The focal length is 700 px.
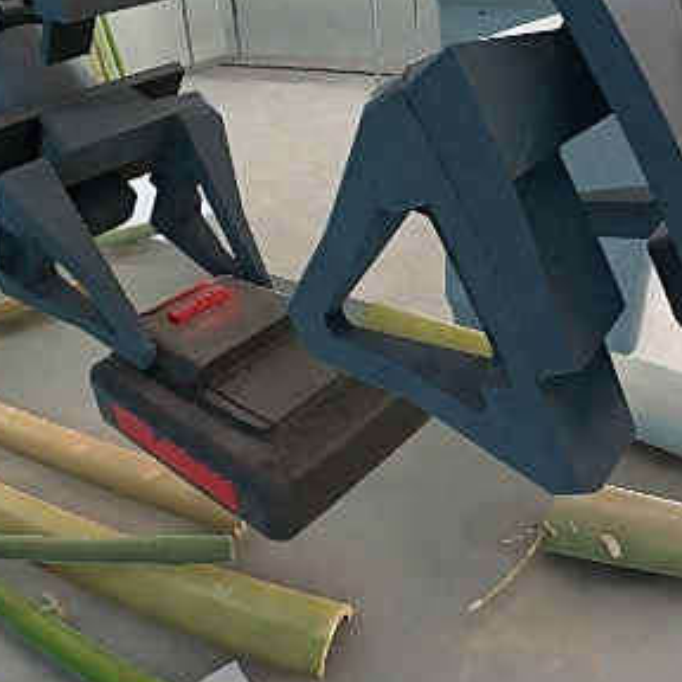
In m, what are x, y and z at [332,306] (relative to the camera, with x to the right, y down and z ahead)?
(-0.002, -0.007, 0.143)

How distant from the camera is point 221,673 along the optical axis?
0.969ft

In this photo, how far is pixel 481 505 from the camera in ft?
1.253

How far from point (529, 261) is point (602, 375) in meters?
0.030

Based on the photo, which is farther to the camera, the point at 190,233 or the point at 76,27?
the point at 190,233

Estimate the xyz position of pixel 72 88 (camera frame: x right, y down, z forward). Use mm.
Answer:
(-105, -99, 247)

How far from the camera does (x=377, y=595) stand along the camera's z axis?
0.336 metres

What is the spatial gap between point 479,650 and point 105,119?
0.284 m

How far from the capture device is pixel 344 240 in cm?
12.2

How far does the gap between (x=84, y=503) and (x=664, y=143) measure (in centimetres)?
39.0

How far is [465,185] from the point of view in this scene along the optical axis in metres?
0.086

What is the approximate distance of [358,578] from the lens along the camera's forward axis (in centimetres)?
34.5

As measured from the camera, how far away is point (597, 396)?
0.103 m

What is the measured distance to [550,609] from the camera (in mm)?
319

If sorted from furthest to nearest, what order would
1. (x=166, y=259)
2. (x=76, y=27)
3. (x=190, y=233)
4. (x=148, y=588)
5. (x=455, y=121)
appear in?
(x=166, y=259) > (x=148, y=588) > (x=190, y=233) > (x=76, y=27) > (x=455, y=121)

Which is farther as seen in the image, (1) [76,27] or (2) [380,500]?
(2) [380,500]

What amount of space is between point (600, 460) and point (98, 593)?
0.304 metres
